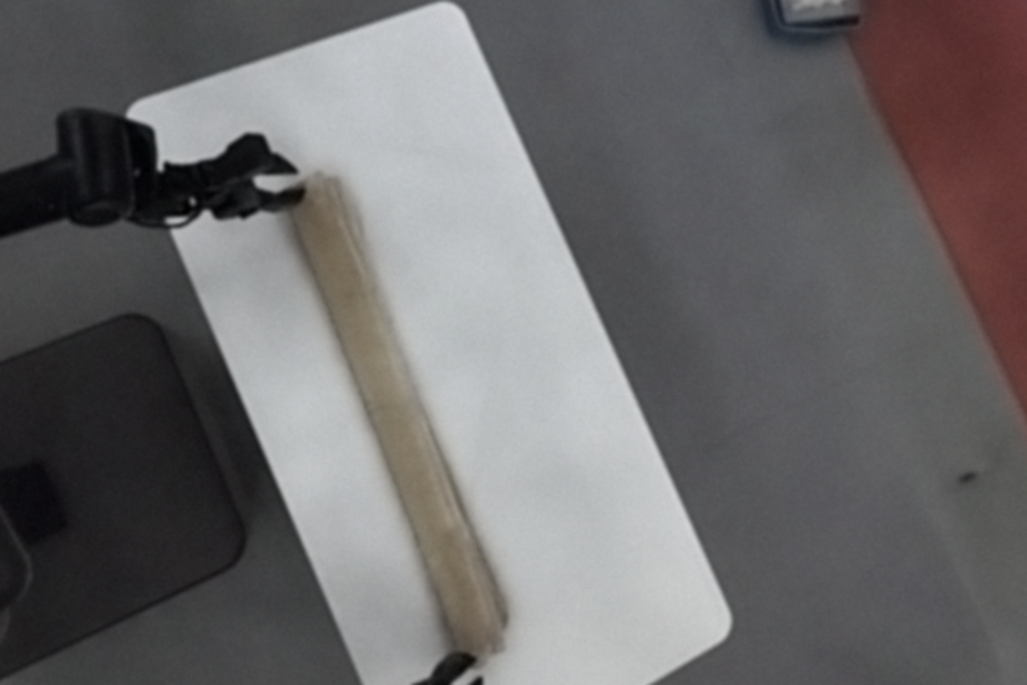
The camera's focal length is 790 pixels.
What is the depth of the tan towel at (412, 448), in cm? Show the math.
Physical span ≈ 80.0 cm
Edge pixels: (308, 175), (492, 655)
Apparent span = √((492 − 308)² + (655 − 175)²) = 514 px
Depth = focal length × physical span ÷ apparent span = 790 × 80.0 ÷ 514 = 123.0 cm
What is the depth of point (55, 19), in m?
2.00
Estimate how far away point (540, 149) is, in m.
2.24
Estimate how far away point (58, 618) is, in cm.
153.7
